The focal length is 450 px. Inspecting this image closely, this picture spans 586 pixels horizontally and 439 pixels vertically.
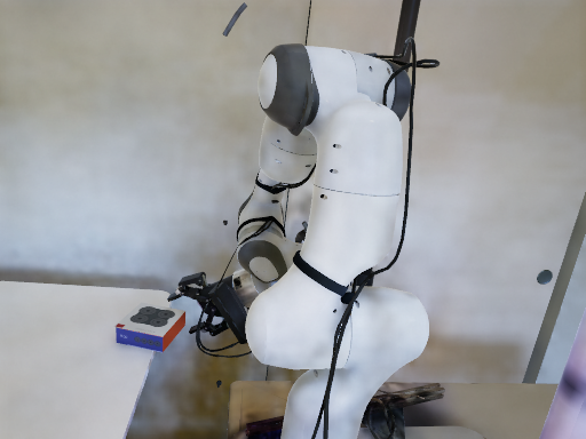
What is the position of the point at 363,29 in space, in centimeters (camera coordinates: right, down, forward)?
(20.1, -54.4, 127.3)

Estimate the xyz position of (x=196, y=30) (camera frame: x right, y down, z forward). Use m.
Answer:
(-0.268, -0.525, 1.237)

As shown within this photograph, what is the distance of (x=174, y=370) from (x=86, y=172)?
0.75 meters

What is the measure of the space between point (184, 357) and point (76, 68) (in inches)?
38.96

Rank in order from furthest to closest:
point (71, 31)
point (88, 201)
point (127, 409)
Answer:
point (88, 201) > point (71, 31) > point (127, 409)

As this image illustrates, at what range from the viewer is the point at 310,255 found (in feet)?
1.84

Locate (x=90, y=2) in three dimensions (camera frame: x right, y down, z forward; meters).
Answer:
(-0.541, -0.581, 1.193)

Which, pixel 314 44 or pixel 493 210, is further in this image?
pixel 493 210

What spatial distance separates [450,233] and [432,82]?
50.1 cm

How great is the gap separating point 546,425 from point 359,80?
423 millimetres

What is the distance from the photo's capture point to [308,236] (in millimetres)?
572

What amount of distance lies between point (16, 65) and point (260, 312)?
1.12 m

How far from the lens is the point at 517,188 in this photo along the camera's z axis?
57.93 inches

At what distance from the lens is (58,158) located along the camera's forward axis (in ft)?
4.31

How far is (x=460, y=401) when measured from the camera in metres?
1.08

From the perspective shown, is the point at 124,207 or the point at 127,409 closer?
the point at 127,409

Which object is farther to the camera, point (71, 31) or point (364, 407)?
point (71, 31)

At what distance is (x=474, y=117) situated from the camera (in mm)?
1383

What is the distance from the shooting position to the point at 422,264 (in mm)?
1532

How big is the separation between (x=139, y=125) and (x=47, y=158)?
28.9 cm

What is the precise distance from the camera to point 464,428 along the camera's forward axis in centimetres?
96.3

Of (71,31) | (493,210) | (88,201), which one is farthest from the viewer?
(493,210)

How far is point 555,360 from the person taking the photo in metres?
1.69
